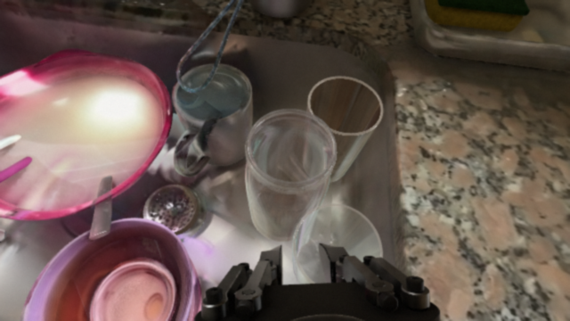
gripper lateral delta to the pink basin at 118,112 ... left by 188 mm
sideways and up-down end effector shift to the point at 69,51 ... left by 253 mm and up by 188 mm
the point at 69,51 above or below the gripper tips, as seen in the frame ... above
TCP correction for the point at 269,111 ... left by 31 mm and up by 130 mm
